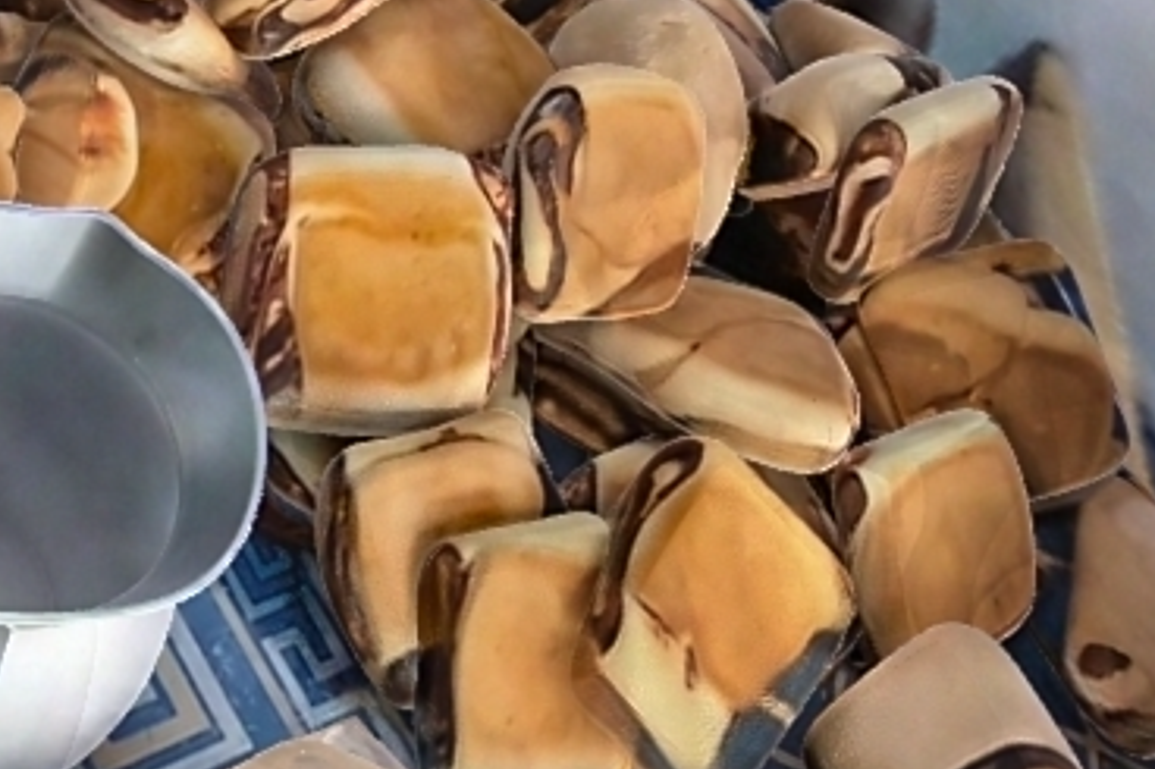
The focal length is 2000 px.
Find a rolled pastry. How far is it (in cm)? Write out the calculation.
Location: (886, 186)
Edges: (869, 284), (959, 81)
Span in the image = √((959 - 869)² + (284 - 81)²) = 222 px
Physical span ≈ 10.5 cm
Distance from the camera = focal length · physical span / span in the image = 2000 · 10.5 / 222 = 94.6 cm
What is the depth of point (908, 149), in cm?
91.0
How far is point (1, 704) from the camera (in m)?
0.63
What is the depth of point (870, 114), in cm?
93.3
